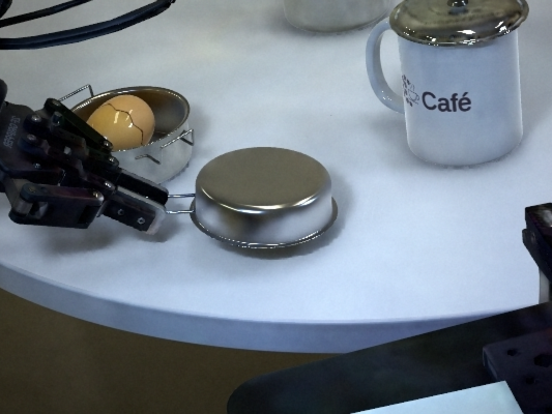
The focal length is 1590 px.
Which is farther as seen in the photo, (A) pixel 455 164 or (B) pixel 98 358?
(B) pixel 98 358

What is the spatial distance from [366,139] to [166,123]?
154 mm

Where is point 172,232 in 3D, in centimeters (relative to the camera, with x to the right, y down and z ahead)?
(-7.1, 1.7, 108.7)

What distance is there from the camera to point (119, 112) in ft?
3.776

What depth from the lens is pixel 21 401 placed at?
2.163 metres

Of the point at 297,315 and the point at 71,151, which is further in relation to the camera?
the point at 71,151

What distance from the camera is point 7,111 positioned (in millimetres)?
1050

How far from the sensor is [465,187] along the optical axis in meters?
1.087

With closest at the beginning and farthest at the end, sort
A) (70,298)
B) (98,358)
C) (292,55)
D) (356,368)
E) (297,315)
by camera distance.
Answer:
(356,368) → (297,315) → (70,298) → (292,55) → (98,358)

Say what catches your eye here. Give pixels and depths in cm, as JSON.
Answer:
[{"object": "pan", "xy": [272, 206], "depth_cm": 101.3}, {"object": "white mug", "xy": [456, 83], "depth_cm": 107.3}]

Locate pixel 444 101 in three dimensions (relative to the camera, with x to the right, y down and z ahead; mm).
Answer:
(115, -72, 1083)

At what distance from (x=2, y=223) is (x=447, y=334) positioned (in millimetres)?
385

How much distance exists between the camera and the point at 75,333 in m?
2.280

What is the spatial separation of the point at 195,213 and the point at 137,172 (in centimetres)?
9.1

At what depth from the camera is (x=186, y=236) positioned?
3.543ft

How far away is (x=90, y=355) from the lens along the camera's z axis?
223.1 centimetres

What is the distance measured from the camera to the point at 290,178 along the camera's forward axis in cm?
104.4

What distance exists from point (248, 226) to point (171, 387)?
45.62 inches
